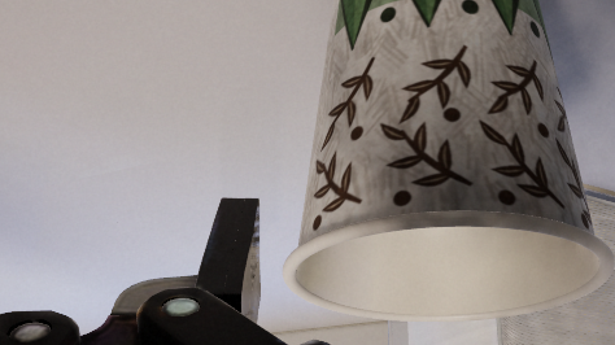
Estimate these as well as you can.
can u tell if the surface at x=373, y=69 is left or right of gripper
Left.
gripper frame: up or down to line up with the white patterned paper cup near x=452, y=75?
Up.
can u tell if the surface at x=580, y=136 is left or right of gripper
Right.
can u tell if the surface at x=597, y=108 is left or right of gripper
Right.
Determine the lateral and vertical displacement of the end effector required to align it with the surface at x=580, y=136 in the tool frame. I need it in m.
Right by 0.095 metres, down by 0.059 metres.
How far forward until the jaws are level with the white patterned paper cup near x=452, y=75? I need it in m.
About 0.051 metres.
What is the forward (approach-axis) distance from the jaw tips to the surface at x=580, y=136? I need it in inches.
About 8.7 inches.
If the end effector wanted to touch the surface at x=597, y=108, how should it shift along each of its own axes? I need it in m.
Right by 0.094 metres, down by 0.039 metres, forward by 0.201 metres.
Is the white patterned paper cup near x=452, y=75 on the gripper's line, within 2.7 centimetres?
Yes.
